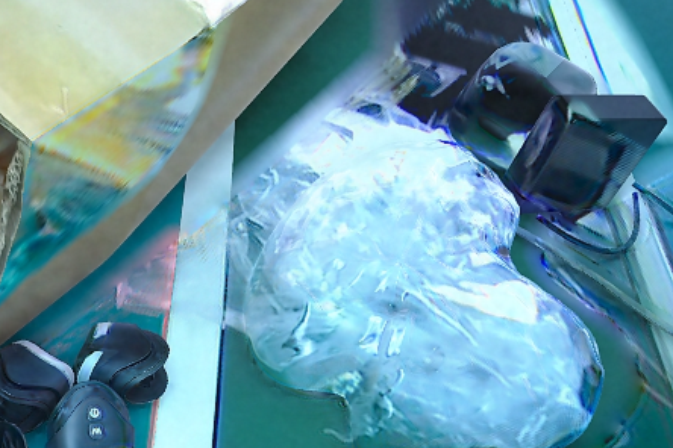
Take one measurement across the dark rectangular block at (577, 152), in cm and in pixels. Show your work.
Real size ~ 13.8 cm
Opposite edges: (534, 213), (621, 94)
Size in pixels = sqrt((621 - 534)**2 + (213 - 94)**2) = 147 px
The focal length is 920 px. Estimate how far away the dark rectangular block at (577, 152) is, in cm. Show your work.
Depth = focal length * real size / size in pixels = 920 * 13.8 / 147 = 86.4 cm
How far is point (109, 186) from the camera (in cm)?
50.7
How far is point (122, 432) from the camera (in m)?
0.568
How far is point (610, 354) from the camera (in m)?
0.802
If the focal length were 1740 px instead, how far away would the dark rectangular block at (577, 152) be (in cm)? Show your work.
Depth = focal length * real size / size in pixels = 1740 * 13.8 / 147 = 163.3 cm
